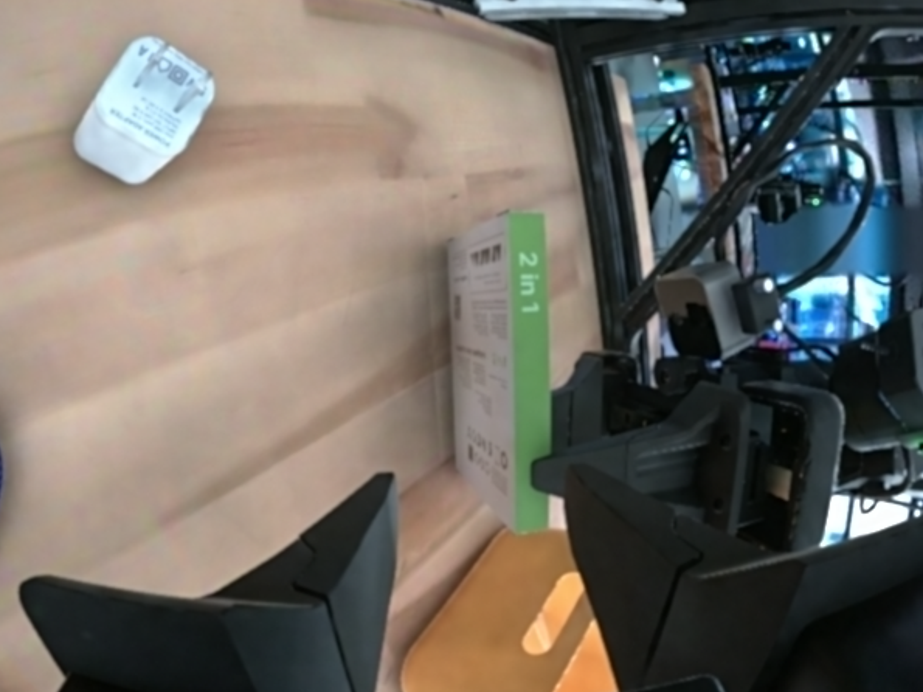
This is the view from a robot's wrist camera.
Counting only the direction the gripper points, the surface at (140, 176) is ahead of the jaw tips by 3 centimetres.
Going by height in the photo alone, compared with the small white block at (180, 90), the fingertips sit lower.
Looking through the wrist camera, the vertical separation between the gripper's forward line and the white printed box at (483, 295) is 3 centimetres up.
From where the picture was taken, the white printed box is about 19 centimetres away.
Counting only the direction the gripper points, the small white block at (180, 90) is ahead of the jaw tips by 2 centimetres.
